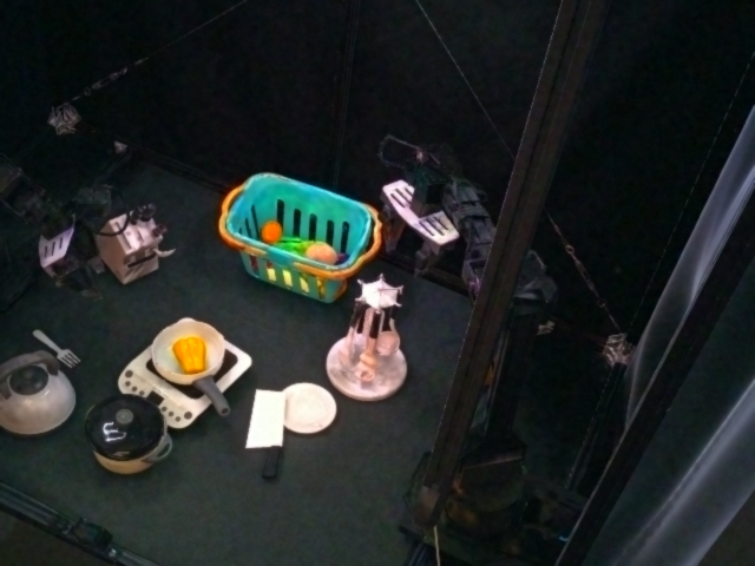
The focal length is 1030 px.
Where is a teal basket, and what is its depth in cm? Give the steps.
Pixel: (273, 186)
Endpoints: (221, 210), (369, 261)
Apparent size = √((369 - 221)² + (261 - 210)²) = 157 px
Actual size ≈ 27.8 cm
Depth = focal length × actual size / apparent size = 1030 × 27.8 / 157 = 182.4 cm
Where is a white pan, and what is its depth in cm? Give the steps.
Pixel: (164, 353)
Endpoints: (187, 384), (221, 333)
Apparent size = √((221 - 187)² + (384 - 333)²) = 61 px
Actual size ≈ 10.5 cm
Depth = focal length × actual size / apparent size = 1030 × 10.5 / 61 = 177.3 cm
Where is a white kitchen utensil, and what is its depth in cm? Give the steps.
Pixel: (263, 430)
Endpoints: (249, 430), (282, 436)
Apparent size = √((282 - 249)² + (436 - 430)²) = 34 px
Actual size ≈ 5.6 cm
Depth = focal length × actual size / apparent size = 1030 × 5.6 / 34 = 169.6 cm
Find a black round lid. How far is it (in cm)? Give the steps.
Pixel: (132, 420)
Endpoints: (84, 427), (163, 427)
Apparent size = 163 - 84 = 79 px
Actual size ≈ 11.7 cm
Depth = focal length × actual size / apparent size = 1030 × 11.7 / 79 = 152.5 cm
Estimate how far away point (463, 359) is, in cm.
69.0
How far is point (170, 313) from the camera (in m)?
1.80
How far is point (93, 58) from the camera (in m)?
1.96
